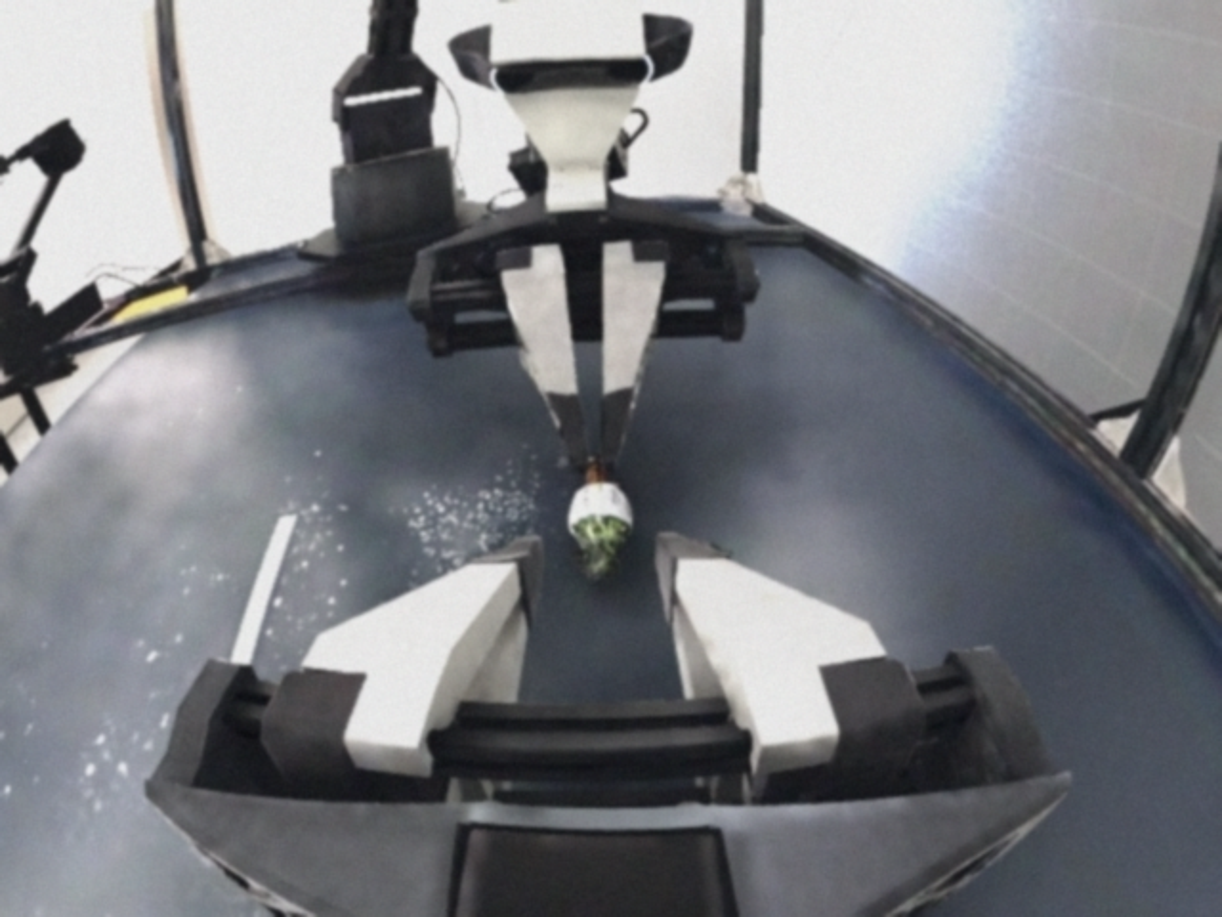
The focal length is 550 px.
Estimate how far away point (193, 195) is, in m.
0.529
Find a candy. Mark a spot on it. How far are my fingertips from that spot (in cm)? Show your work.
Where the fingertips would meet: pixel (600, 559), depth ~ 15.8 cm
Candy: pixel (615, 514), depth ~ 18.5 cm
Forward = object depth - fingertip depth = 18.5 - 15.8 = 2.7 cm
Right of the fingertips ~ 0.5 cm
Down from the fingertips ~ -1.0 cm
Straight-line distance = sqrt(forward**2 + right**2 + down**2) = sqrt(2.7**2 + 0.5**2 + (-1.0)**2) = 2.9 cm
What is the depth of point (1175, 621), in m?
0.148
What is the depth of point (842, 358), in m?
0.333
